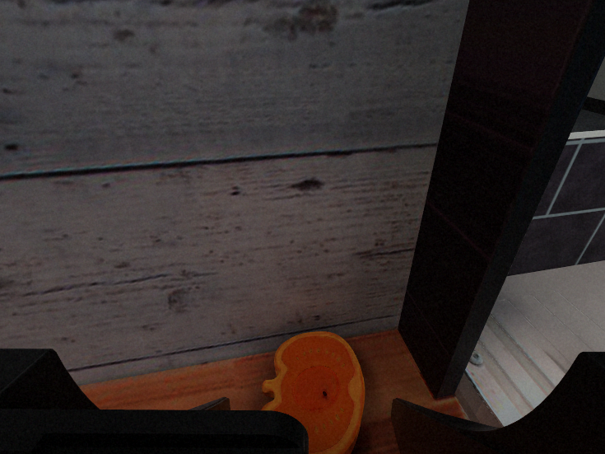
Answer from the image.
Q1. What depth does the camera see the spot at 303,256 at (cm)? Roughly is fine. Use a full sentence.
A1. The spot at 303,256 is at a depth of 16 centimeters.

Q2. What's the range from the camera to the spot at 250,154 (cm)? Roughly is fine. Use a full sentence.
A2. Relative to the camera, the spot at 250,154 sits at a depth of 12 centimeters.

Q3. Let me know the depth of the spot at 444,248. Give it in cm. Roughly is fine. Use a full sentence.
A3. Relative to the camera, the spot at 444,248 sits at a depth of 14 centimeters.

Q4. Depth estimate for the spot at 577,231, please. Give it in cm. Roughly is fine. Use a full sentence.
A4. Along the camera's viewing axis, the spot at 577,231 is 20 centimeters out.

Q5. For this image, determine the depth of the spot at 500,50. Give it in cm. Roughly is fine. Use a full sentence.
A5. The spot at 500,50 is at a depth of 10 centimeters.

